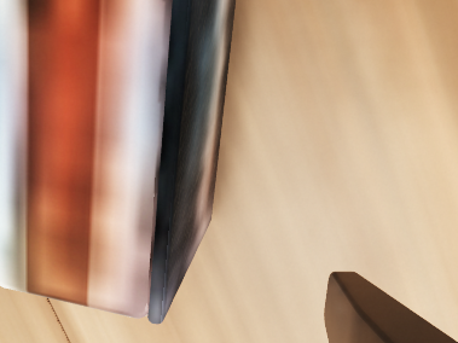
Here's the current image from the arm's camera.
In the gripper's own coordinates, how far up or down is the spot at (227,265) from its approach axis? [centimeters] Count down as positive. 3.8
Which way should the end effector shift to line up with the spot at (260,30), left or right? right
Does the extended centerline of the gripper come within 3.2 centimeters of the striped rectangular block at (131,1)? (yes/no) No.
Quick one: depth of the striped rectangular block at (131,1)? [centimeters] 11.7
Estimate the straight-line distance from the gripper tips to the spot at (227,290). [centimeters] 8.6
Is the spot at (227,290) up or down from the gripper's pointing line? down
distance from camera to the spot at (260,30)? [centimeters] 16.5
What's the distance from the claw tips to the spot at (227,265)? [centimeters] 8.2
